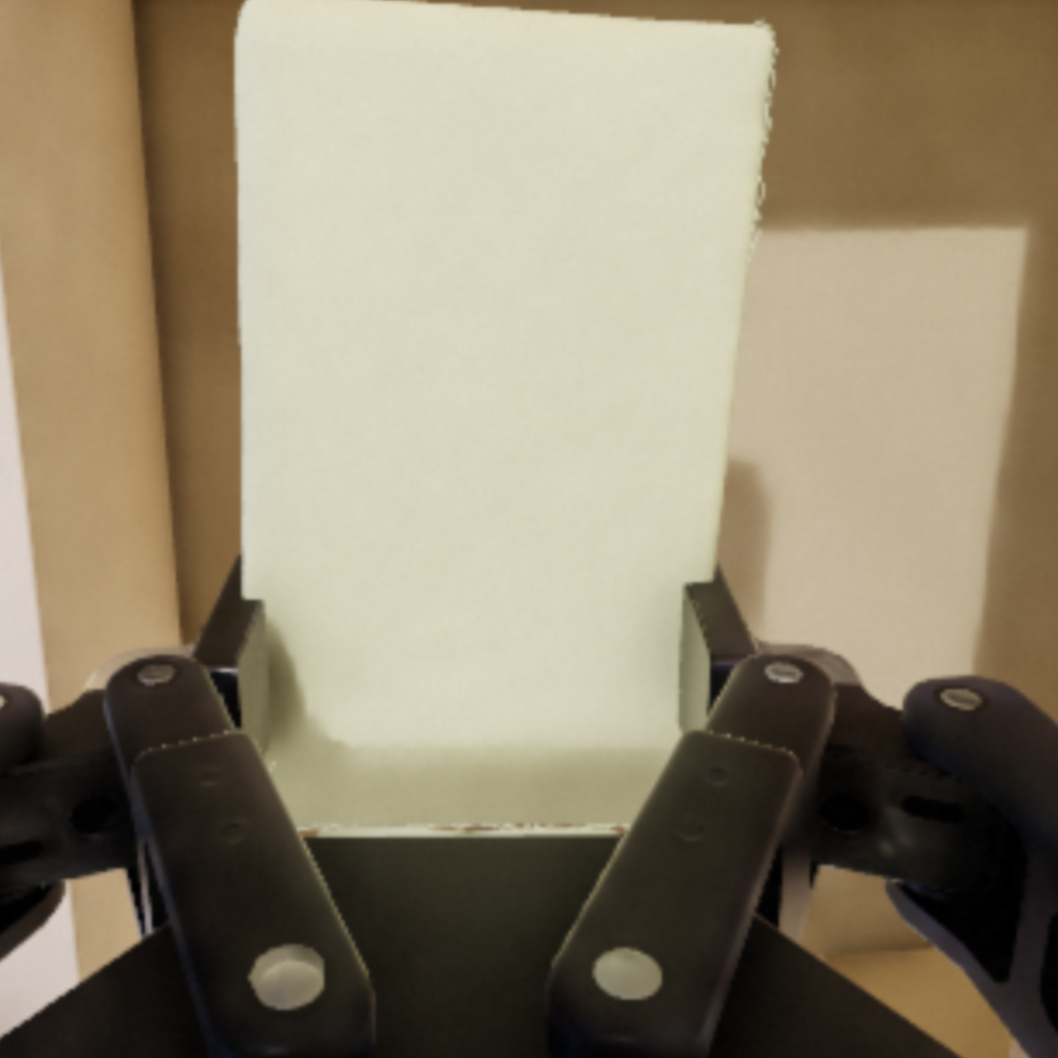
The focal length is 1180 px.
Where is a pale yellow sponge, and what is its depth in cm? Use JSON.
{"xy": [418, 325], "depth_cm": 15.2}
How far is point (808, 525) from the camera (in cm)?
35.2
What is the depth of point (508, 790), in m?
0.173
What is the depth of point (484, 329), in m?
0.153
